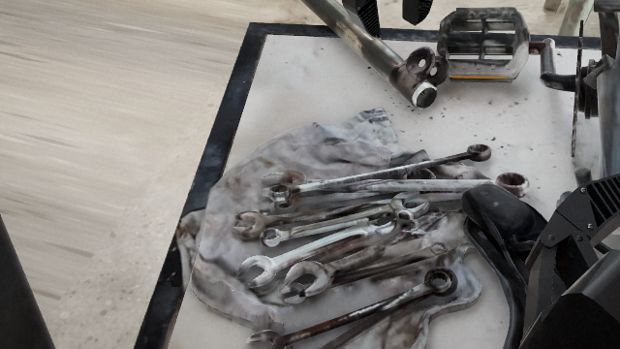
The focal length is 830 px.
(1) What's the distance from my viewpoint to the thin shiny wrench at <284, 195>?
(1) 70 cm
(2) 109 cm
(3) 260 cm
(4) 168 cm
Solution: 1
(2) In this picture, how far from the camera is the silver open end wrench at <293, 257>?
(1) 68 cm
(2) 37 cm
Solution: 1
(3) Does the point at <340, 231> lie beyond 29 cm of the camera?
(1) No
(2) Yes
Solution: 2
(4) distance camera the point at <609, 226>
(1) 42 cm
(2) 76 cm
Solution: 1
